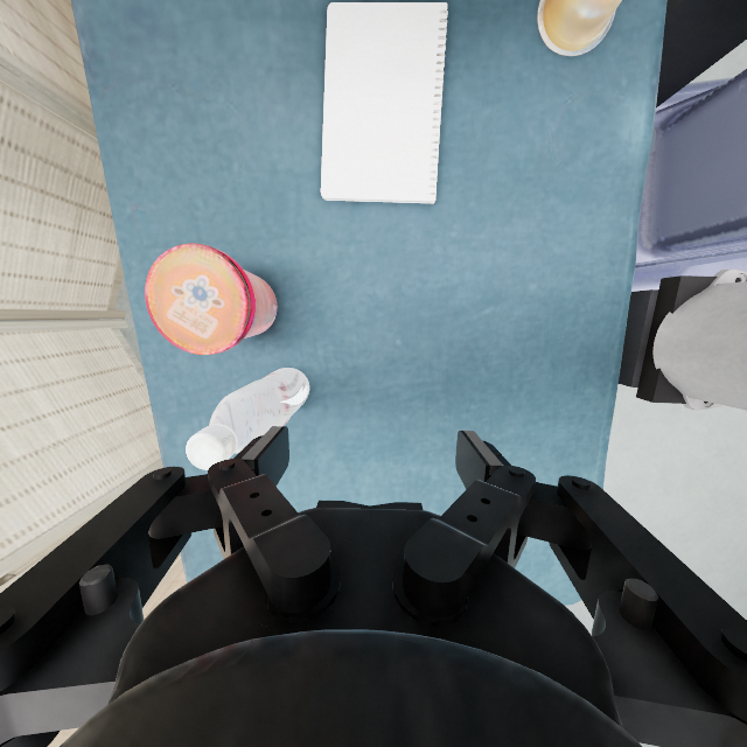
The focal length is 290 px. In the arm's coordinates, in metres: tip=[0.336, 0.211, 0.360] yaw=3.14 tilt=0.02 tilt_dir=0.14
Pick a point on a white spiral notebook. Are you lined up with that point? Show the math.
White spiral notebook: pixel (378, 134)
Where the gripper would land: (378, 360)
Gap right in the picture ~ -0.005 m
Gap up in the picture ~ 0.290 m
Picture right, in the arm's axes = (cos(yaw), sin(yaw)) = (cos(3.14), sin(3.14)) = (-1.000, 0.002)
Picture up, in the arm's axes = (-sin(yaw), cos(yaw)) = (-0.002, -1.000)
Move = gap right * picture right + gap up * picture up = -0.005 * (-1.000, 0.002) + 0.290 * (-0.002, -1.000) = (0.004, -0.290) m
Target = tip + move = (0.336, 0.211) + (0.004, -0.290) = (0.340, -0.079) m
Distance to move = sqrt(0.004**2 + (-0.290)**2) = 0.290 m
Lined up (within 0.02 m)? 0.290 >= 0.02, so no
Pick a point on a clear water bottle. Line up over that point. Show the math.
Clear water bottle: pixel (267, 406)
Where the gripper would land: (378, 360)
Gap right in the picture ~ -0.109 m
Gap up in the picture ~ -0.024 m
Picture right, in the arm's axes = (cos(yaw), sin(yaw)) = (cos(3.14), sin(3.14)) = (-1.000, 0.002)
Picture up, in the arm's axes = (-sin(yaw), cos(yaw)) = (-0.002, -1.000)
Move = gap right * picture right + gap up * picture up = -0.109 * (-1.000, 0.002) + (-0.024) * (-0.002, -1.000) = (0.109, 0.024) m
Target = tip + move = (0.336, 0.211) + (0.109, 0.024) = (0.445, 0.235) m
Distance to move = sqrt(0.109**2 + 0.024**2) = 0.112 m
Lined up before moving (within 0.02 m)? 0.112 >= 0.02, so no
